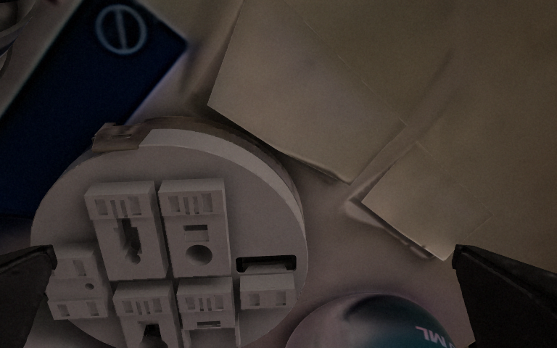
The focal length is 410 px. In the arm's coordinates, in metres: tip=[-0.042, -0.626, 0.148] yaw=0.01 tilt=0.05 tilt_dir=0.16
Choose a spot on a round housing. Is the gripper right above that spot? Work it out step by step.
Round housing: pixel (116, 141)
Spot straight below the gripper: (254, 121)
Offset right in the image ≈ -0.046 m
Offset up in the image ≈ 0.000 m
Image right, in the arm's axes = (cos(yaw), sin(yaw)) = (cos(0.01), sin(0.01)) = (1.000, 0.010)
Image up, in the arm's axes = (-sin(yaw), cos(yaw)) = (-0.010, 1.000)
Move = offset right · image right + offset up · image up = -0.046 · (1.000, 0.010) + 0.000 · (-0.010, 1.000) = (-0.046, 0.000) m
Goal = tip + move = (-0.042, -0.626) + (-0.046, 0.000) = (-0.088, -0.626) m
Length of the move = √((-0.046)² + 0.000²) = 0.046 m
Lined up (within 0.02 m)? 0.046 ≥ 0.02, so no
